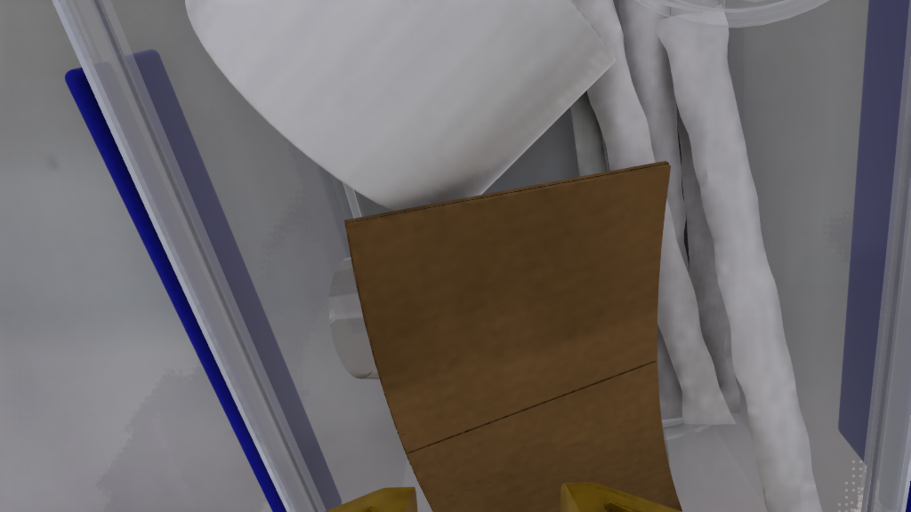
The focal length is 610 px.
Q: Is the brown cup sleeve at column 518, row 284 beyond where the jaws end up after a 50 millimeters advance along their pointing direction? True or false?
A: false
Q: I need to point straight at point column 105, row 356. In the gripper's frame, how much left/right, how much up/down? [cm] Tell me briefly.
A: Move 11 centimeters left and 3 centimeters down.
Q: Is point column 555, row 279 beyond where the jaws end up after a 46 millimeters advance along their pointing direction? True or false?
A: false
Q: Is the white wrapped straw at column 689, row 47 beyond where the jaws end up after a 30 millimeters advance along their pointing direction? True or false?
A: true
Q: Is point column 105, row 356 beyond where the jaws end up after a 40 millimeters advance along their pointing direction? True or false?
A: true
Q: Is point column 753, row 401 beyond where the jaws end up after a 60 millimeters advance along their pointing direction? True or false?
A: false
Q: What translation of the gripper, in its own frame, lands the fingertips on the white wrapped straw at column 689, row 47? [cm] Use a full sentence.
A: The gripper should go 4 centimeters right, 6 centimeters up and 6 centimeters forward.
